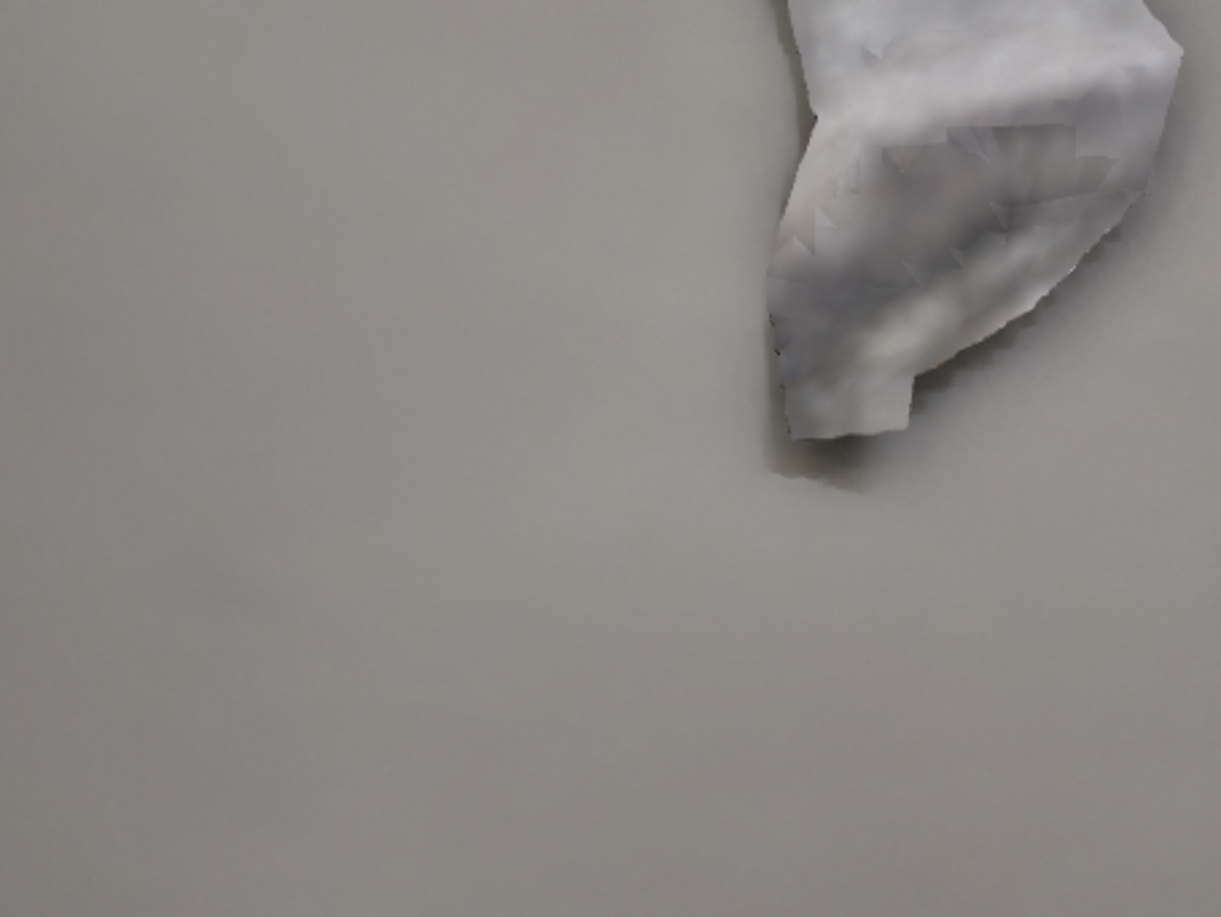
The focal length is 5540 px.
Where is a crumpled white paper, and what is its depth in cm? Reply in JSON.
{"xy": [1004, 87], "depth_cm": 77.5}
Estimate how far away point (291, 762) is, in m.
0.740
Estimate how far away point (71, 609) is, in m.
0.750
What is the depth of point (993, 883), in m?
0.733
